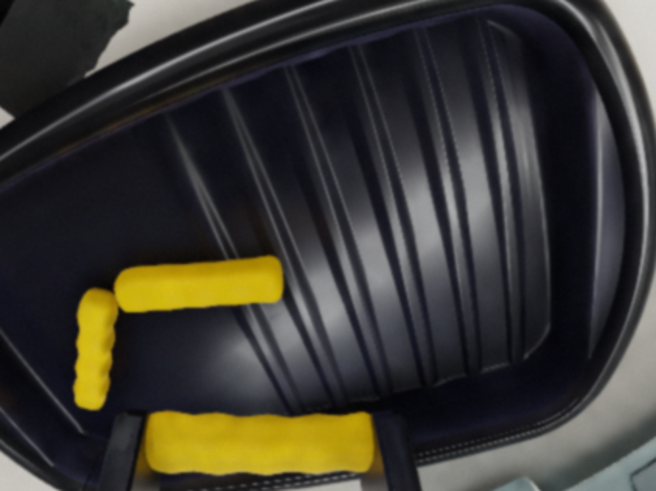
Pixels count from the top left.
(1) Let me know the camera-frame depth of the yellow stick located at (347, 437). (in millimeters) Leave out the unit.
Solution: 92
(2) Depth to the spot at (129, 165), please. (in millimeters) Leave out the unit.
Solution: 123
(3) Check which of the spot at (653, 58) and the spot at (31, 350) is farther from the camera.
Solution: spot at (31, 350)
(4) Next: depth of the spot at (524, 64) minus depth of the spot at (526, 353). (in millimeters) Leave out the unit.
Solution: -47
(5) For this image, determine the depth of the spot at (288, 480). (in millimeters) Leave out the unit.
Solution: 150
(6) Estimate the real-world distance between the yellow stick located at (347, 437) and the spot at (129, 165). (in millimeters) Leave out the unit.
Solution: 94
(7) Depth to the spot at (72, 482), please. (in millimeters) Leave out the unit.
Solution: 158
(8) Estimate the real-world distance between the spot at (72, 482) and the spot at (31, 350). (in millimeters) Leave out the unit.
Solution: 62
